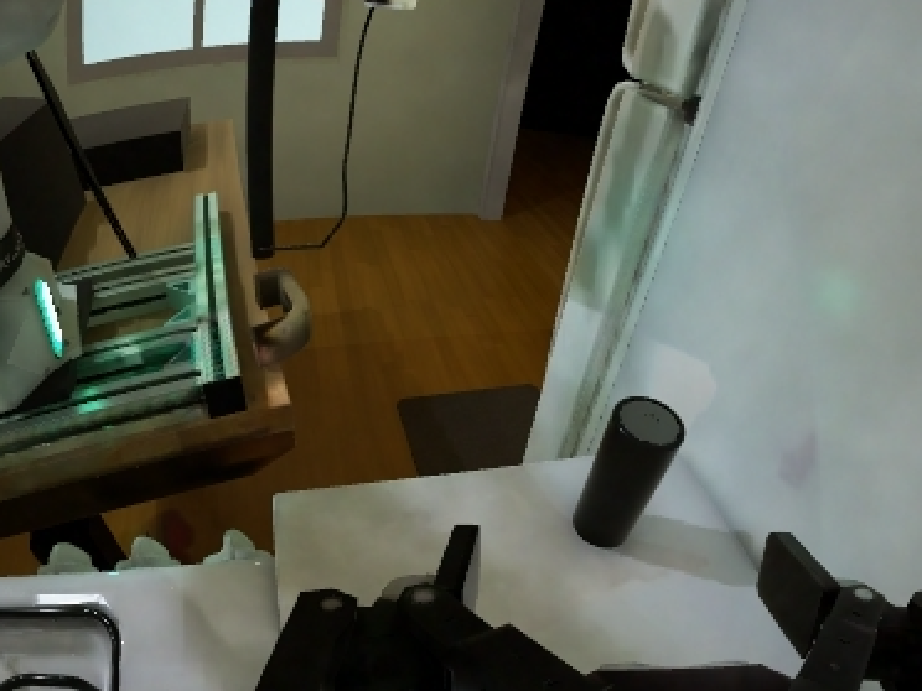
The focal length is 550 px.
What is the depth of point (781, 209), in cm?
27.8
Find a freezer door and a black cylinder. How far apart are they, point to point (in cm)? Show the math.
Freezer door: at (670, 43), depth ~ 31.7 cm
Black cylinder: at (640, 434), depth ~ 26.8 cm
Gap across the image ~ 27.6 cm
Depth gap = 31.7 - 26.8 = 4.9 cm
Straight-line distance = sqrt(gap across the image**2 + depth gap**2) = sqrt(27.6**2 + 4.9**2) = 28.0 cm
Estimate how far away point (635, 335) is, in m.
0.434
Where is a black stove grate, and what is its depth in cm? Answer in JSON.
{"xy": [28, 679], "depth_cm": 16.3}
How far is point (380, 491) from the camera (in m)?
0.321
